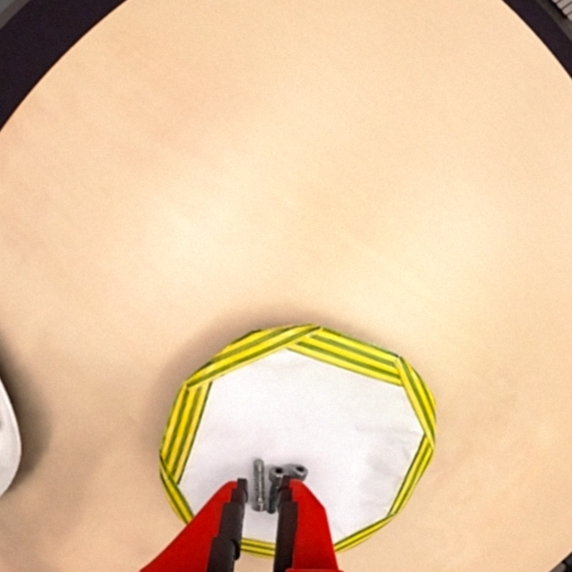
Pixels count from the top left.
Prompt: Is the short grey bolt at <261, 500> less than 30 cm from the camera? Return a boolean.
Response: true

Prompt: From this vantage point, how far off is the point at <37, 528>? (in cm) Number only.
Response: 14.2

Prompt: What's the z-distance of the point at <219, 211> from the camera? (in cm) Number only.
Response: 15.5

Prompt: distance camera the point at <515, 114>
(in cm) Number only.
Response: 18.0

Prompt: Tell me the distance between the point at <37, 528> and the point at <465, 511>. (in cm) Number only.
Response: 34.6

